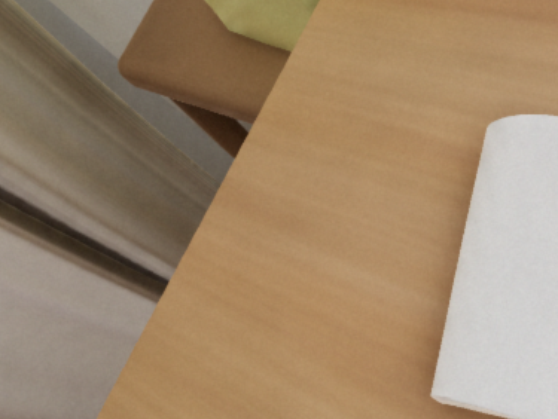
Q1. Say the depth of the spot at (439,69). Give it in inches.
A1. 9.0 in

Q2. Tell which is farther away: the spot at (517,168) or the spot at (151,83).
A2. the spot at (151,83)

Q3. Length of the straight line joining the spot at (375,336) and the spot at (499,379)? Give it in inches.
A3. 2.1 in

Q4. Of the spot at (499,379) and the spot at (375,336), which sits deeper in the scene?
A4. the spot at (375,336)

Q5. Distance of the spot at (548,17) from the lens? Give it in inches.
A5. 8.5 in

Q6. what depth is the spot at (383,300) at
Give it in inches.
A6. 8.1 in

